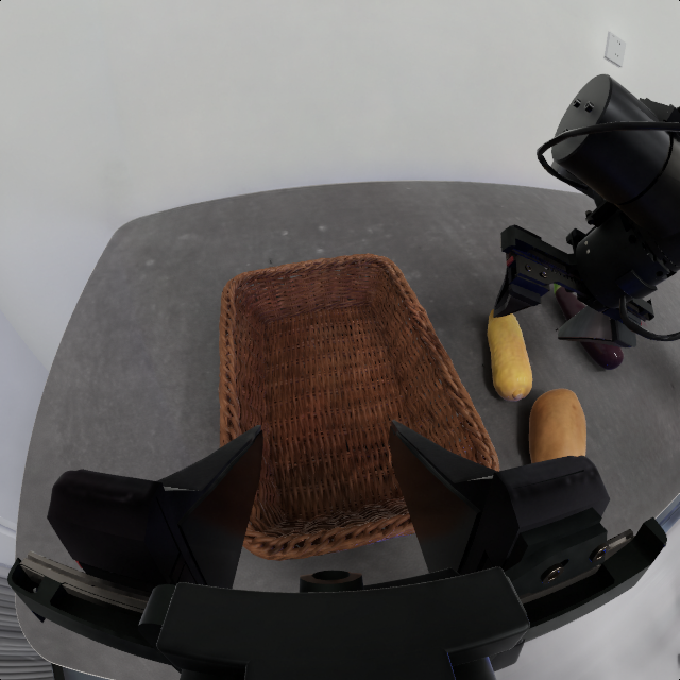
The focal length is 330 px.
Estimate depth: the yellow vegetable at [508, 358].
Measured from the camera, the yellow vegetable at [508, 358] is 304 mm away.
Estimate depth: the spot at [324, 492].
Measured from the camera, the spot at [324, 492] is 251 mm away.
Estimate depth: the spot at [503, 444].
Measured from the camera, the spot at [503, 444] is 285 mm away.
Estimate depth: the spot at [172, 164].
Measured from the camera, the spot at [172, 164] is 552 mm away.
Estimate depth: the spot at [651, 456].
Measured from the camera, the spot at [651, 456] is 255 mm away.
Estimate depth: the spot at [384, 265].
Measured from the camera, the spot at [384, 265] is 362 mm away.
